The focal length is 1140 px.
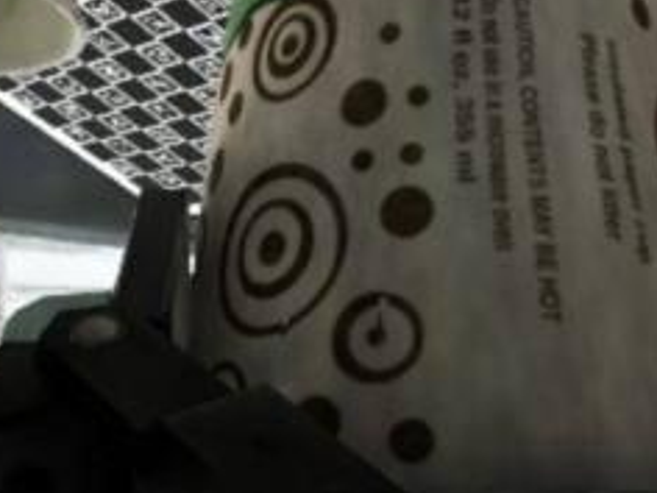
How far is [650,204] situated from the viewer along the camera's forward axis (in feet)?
0.449

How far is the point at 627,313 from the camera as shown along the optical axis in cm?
12.9

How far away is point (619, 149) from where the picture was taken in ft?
0.451

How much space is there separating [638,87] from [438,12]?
1.06 inches

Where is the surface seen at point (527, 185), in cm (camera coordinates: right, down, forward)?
(2.2, -0.7, 13.1)

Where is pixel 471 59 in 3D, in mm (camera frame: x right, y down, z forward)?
(17, -22, 137)

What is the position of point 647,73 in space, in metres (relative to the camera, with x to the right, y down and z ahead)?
(0.040, -0.022, 0.146)

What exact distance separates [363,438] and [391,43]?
48 millimetres

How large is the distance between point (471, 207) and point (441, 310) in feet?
0.041

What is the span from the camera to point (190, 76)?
592 mm

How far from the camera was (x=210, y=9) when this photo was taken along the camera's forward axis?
1.753 feet

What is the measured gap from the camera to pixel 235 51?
0.519 ft

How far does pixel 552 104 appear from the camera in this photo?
13.6cm

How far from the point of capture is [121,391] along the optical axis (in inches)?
4.15

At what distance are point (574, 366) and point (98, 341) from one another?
5.0 cm

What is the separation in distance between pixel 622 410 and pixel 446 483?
0.021 metres

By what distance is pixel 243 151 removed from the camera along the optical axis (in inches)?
5.81
